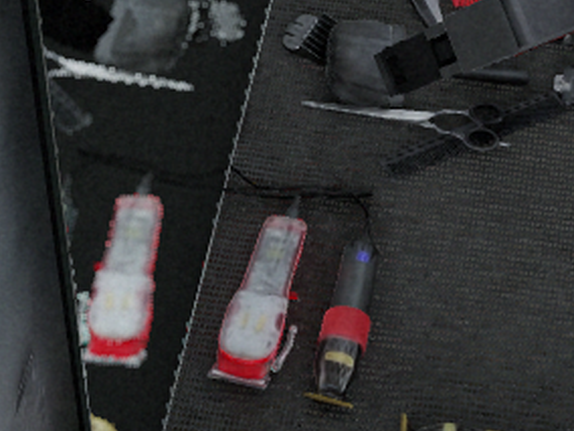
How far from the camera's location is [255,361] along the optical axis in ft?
4.75

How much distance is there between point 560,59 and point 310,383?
417mm

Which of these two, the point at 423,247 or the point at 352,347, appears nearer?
the point at 352,347

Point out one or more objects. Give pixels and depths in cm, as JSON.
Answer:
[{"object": "black comb", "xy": [395, 160], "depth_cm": 160.6}]

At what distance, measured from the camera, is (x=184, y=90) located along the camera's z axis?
130.6cm

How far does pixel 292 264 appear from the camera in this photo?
4.938ft

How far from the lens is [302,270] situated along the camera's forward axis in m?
1.54

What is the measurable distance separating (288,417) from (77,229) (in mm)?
480

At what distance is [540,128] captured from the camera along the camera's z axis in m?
1.64

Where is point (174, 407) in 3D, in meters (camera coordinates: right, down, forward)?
(-0.087, 0.149, 1.460)

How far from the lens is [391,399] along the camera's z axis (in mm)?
1462

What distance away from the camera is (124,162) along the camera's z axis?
1121 millimetres

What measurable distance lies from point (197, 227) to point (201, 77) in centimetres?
14.3

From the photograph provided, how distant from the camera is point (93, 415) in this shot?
1143 millimetres

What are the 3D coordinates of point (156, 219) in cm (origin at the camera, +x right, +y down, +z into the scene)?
(-8.8, 0.3, 126.7)
